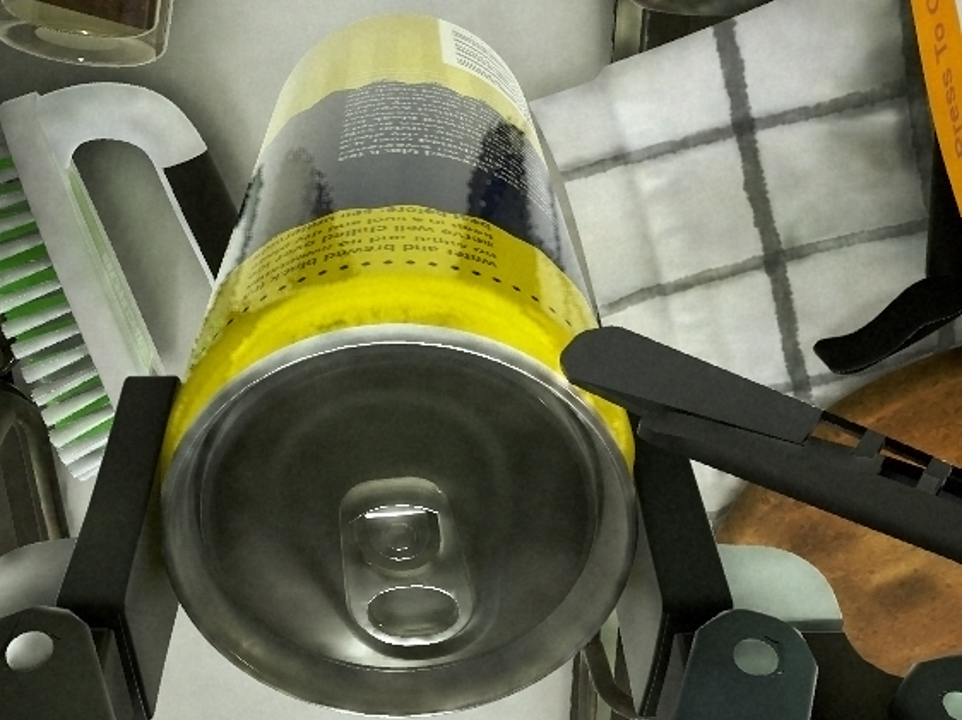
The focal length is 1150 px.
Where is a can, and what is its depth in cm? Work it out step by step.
Pixel: (430, 517)
Opposite edges: (207, 304), (635, 450)
Size in the image = sqrt((635 - 207)^2 + (450 - 304)^2) = 452 px
Real size: about 5.4 cm
Depth = focal length * real size / size in the image = 1150 * 5.4 / 452 = 13.7 cm
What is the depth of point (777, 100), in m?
0.270
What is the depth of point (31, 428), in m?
0.352
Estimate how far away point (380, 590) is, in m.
0.133
